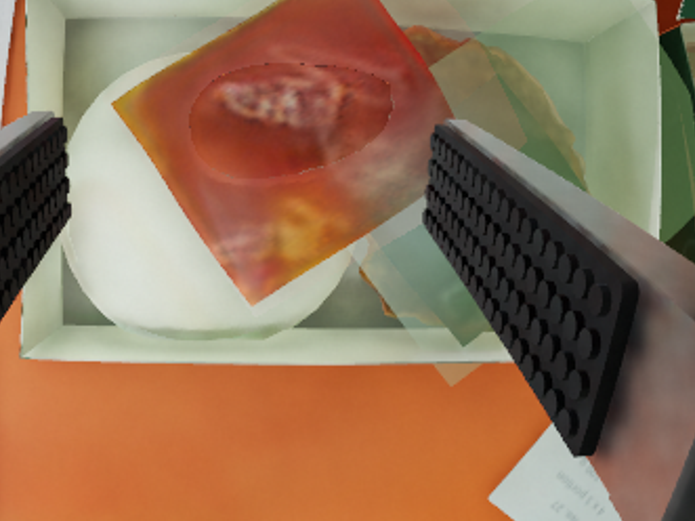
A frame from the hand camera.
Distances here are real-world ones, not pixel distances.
distance the spot at (70, 108) to the spot at (328, 486): 6 inches
the red sauce sachet at (320, 179) range from camera: 7 inches
the spot at (567, 351) distance from viewpoint: 3 inches
